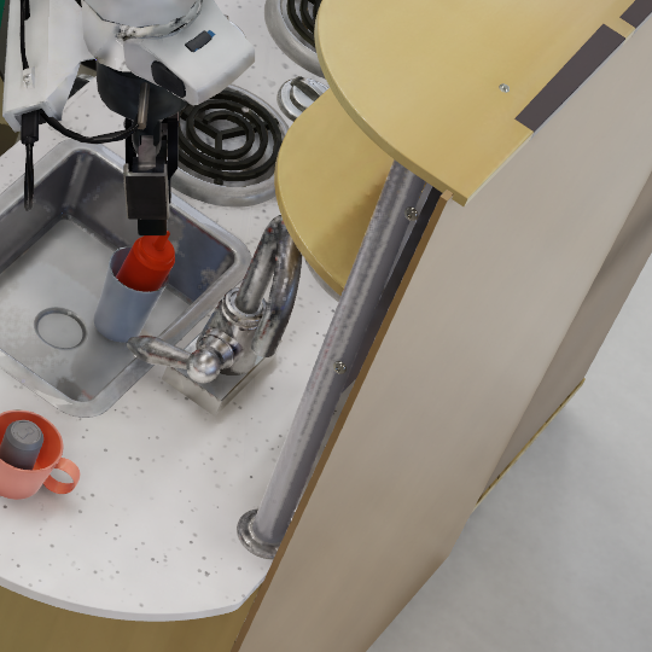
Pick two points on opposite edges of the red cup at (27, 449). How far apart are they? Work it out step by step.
Physical size ≈ 6.1 cm
Edges: (23, 410), (33, 493)
Size in pixels = √((33 - 23)² + (493 - 410)²) = 84 px
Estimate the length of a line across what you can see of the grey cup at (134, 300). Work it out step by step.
Physical size ≈ 4.3 cm
Edges: (104, 284), (152, 310)
Size in pixels = √((152 - 104)² + (310 - 284)²) = 55 px
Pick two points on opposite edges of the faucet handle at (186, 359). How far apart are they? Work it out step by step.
Physical size ≈ 7.0 cm
Edges: (138, 358), (231, 360)
Size in pixels = √((231 - 138)² + (360 - 358)²) = 93 px
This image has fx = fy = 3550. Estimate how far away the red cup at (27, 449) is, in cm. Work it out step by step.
Distance from the camera = focal length · physical size / size in pixels = 3550 · 6.1 / 84 = 257.8 cm
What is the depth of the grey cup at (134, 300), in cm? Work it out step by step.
Distance from the camera = focal length · physical size / size in pixels = 3550 · 4.3 / 55 = 277.5 cm
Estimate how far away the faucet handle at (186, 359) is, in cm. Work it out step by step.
Distance from the camera = focal length · physical size / size in pixels = 3550 · 7.0 / 93 = 267.2 cm
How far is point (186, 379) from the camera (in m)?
2.66
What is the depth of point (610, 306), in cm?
338.4
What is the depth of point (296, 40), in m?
2.96
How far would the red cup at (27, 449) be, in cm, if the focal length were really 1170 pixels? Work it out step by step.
Distance from the camera = focal length · physical size / size in pixels = 1170 · 6.1 / 84 = 85.0 cm
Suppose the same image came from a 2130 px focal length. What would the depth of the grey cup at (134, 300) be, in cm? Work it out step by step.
Distance from the camera = focal length · physical size / size in pixels = 2130 · 4.3 / 55 = 166.5 cm
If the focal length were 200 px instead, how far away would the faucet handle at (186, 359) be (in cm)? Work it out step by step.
Distance from the camera = focal length · physical size / size in pixels = 200 · 7.0 / 93 = 15.1 cm
